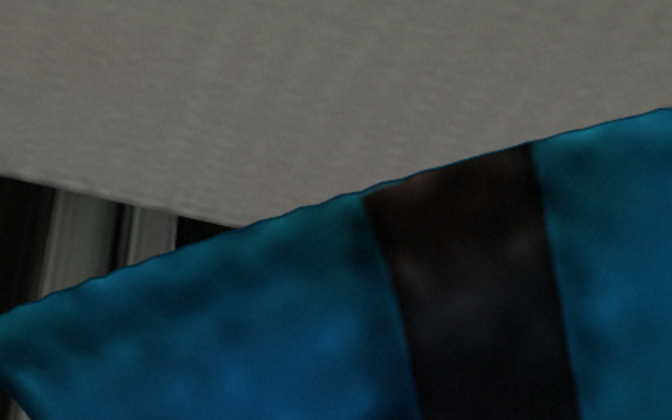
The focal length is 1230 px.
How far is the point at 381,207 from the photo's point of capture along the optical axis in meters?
0.094

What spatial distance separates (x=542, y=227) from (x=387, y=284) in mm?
13

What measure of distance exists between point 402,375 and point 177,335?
0.061ft

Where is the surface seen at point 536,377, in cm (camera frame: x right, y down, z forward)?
(1.5, 1.2, 9.2)

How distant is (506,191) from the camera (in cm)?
9.4

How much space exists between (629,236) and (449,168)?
1.5 centimetres

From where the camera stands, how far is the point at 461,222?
0.095 m

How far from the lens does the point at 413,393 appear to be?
94mm

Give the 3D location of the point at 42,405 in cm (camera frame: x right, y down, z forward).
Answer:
(-2.4, 1.6, 10.2)

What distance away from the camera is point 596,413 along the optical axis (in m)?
0.090

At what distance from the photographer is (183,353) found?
3.90 inches

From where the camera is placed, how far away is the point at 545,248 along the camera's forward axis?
0.310ft

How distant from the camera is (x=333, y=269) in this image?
3.81 inches
